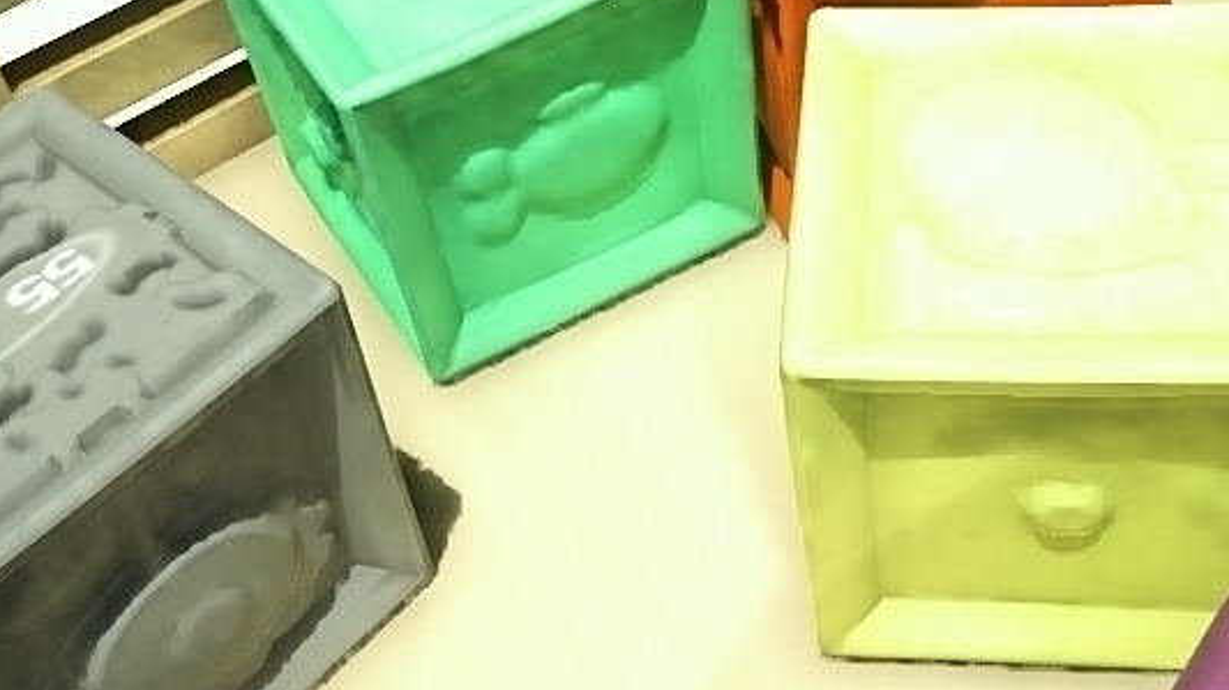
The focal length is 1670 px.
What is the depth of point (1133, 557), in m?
0.174
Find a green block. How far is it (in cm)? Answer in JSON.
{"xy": [487, 54], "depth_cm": 19.2}
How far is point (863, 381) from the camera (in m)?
0.152
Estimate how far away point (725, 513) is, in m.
0.205
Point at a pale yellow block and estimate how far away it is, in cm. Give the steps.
Pixel: (981, 201)
Opposite edges: (1077, 7), (1077, 664)
Span in the image = 664 - 7 = 657 px
Physical span ≈ 7.2 cm
Distance = focal length · physical span / span in the image = 1670 · 7.2 / 657 = 18.3 cm
